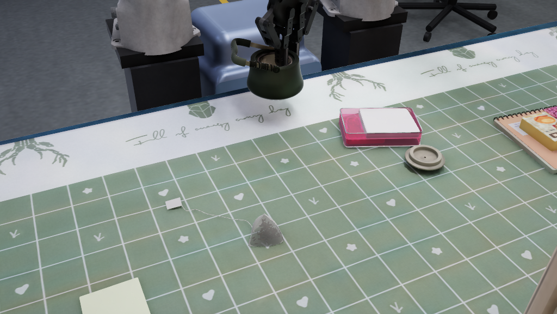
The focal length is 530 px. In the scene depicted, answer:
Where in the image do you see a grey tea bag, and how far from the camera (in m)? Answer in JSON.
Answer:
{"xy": [265, 233], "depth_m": 0.670}

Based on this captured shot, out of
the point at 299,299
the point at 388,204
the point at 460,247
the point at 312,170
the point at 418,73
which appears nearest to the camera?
the point at 299,299

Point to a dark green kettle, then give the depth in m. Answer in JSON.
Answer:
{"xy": [265, 76], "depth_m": 0.852}

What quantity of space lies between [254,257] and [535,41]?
89.4cm

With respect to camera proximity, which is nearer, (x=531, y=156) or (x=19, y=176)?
(x=19, y=176)

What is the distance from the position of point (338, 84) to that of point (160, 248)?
50.6 cm

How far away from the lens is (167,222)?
0.71 meters

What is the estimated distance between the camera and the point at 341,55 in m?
1.29

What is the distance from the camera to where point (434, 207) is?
74.2 cm

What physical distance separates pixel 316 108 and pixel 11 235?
20.64 inches

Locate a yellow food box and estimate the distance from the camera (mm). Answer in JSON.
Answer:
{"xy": [537, 127], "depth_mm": 856}

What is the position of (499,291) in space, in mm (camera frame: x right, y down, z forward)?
(258, 157, 624)

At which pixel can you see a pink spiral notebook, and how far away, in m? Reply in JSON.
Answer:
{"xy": [513, 121], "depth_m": 0.906}

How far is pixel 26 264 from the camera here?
2.129 ft

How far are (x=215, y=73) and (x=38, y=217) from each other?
22.43 inches

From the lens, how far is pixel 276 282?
24.88 inches

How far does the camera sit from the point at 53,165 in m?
0.81

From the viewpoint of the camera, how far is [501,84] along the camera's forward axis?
1.03m

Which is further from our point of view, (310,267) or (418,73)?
(418,73)

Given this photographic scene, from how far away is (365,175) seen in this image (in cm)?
79.9

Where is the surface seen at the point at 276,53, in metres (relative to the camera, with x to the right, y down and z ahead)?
(-0.003, -0.170, 0.878)

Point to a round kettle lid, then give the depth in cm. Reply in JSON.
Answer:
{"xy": [425, 159], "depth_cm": 81.2}
